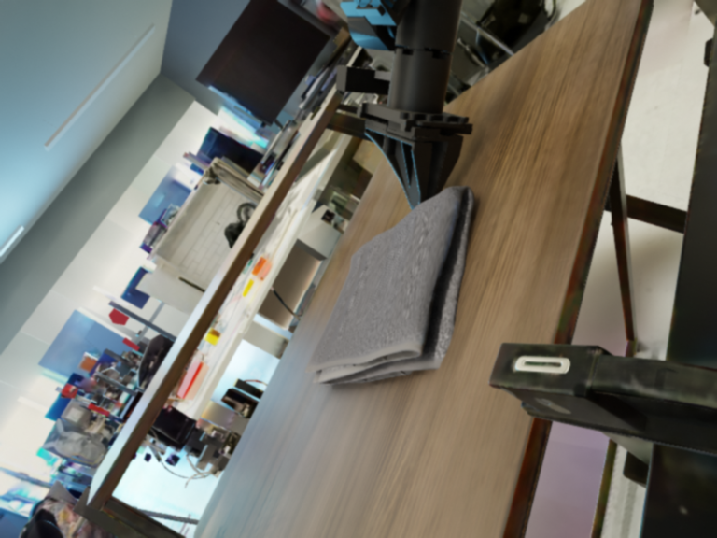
Prompt: I need to know: is the point at (372,431) nearer the camera than the point at (710,521) is?
Response: nope

Prompt: What depth would a depth sensor at the camera report for the grey towel at (401,330)?
Response: 339 mm

Prompt: If I'm looking through this camera, how far away is the point at (655,349)?
Response: 950 mm

